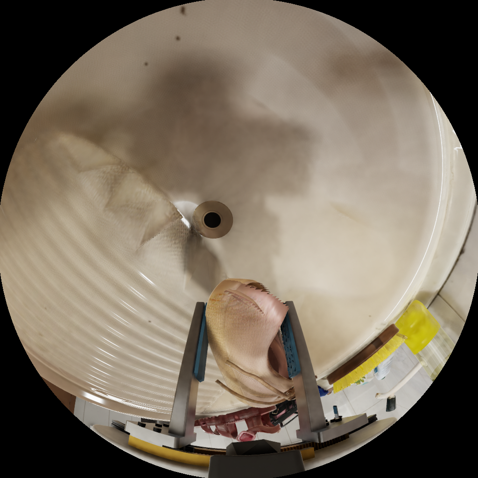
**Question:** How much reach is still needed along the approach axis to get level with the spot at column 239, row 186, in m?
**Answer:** 0.121 m

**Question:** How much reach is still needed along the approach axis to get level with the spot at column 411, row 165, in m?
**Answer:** 0.013 m

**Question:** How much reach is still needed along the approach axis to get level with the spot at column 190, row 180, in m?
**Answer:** 0.117 m

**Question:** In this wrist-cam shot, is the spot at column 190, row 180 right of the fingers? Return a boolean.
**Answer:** false

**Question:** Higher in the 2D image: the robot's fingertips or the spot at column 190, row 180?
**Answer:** the spot at column 190, row 180

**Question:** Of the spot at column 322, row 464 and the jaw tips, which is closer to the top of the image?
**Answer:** the jaw tips

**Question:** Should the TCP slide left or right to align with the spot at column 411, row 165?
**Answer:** right

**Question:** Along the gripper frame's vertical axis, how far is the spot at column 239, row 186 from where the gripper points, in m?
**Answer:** up: 0.065 m

